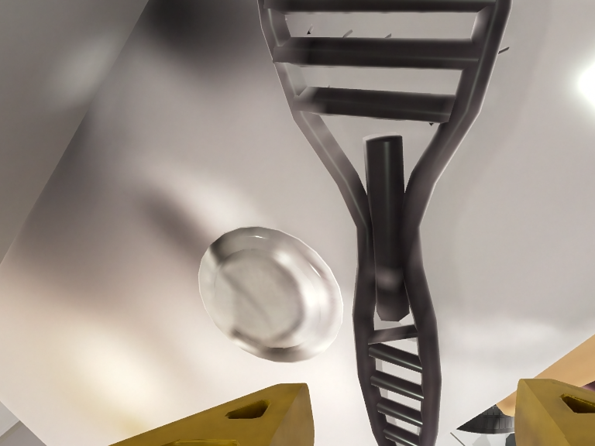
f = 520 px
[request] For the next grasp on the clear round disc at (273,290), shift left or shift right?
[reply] Going by the photo, left.
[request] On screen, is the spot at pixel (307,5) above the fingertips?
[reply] Yes.
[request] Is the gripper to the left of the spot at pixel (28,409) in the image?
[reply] no
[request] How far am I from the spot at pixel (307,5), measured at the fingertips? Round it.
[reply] The gap is 9 centimetres.
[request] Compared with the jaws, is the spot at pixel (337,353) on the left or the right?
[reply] The spot at pixel (337,353)? left.
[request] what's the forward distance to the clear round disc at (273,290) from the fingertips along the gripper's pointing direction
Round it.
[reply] 7 centimetres more.
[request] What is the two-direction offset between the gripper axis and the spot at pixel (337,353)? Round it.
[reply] Move the gripper 2 centimetres to the left and 5 centimetres down.
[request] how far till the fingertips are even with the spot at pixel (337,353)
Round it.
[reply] Approximately 7 centimetres.
